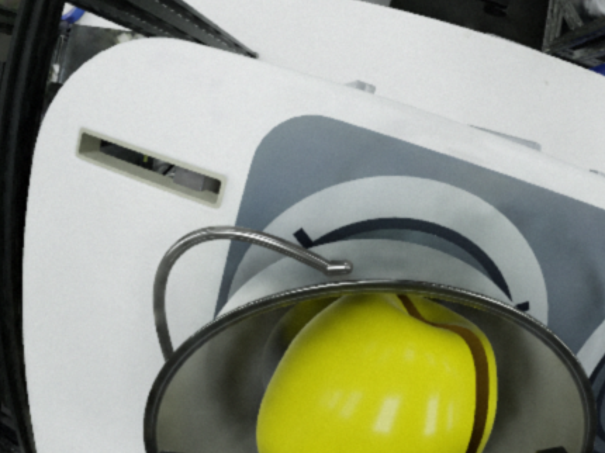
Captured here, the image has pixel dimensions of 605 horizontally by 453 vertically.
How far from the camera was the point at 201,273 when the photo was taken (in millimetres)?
146

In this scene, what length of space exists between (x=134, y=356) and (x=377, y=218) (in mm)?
112

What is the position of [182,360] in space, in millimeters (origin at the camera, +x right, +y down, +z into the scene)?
(-28, 31, 90)

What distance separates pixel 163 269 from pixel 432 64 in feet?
1.981

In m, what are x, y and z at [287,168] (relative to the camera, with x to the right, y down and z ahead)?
(-0.005, -0.018, 0.133)

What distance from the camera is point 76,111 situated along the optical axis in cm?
14.0

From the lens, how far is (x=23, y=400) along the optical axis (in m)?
0.231

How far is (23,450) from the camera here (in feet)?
0.808

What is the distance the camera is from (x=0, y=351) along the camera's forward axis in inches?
8.81

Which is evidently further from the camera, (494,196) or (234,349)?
(234,349)

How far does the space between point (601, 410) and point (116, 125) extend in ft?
0.749

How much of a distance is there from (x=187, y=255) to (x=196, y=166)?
3.1 cm

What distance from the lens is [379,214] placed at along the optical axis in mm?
133

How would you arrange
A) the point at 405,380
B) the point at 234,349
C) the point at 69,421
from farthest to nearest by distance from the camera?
the point at 69,421, the point at 234,349, the point at 405,380

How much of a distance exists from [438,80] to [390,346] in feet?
1.954

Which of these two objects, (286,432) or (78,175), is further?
(78,175)

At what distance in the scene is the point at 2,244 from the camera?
0.692 feet

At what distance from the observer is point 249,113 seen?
0.131 meters

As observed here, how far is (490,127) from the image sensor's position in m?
0.601

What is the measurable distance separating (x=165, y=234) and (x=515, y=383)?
0.136 meters

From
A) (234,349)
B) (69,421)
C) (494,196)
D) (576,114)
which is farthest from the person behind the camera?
(576,114)

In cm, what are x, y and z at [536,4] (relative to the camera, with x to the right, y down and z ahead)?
(88.4, -84.0, 126.9)

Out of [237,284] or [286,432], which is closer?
[286,432]
